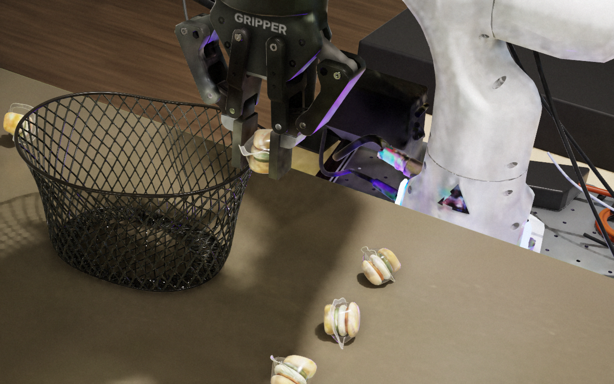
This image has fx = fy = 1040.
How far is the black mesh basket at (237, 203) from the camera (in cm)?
88.0
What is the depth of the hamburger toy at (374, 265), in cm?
91.0
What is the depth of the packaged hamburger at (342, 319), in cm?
81.7
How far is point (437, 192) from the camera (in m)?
1.114
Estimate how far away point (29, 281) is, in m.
0.849
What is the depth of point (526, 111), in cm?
105.9
